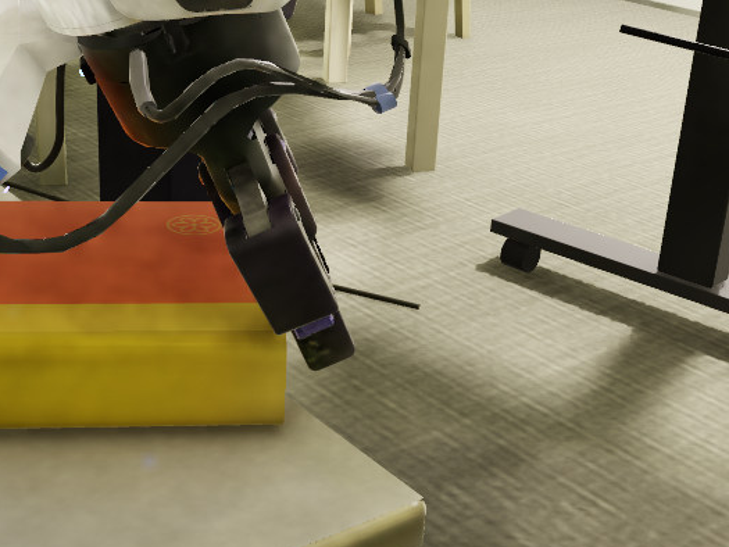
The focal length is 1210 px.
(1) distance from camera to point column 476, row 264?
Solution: 1.83 m
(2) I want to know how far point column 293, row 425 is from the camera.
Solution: 0.51 m
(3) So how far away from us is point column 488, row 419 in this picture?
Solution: 1.41 m
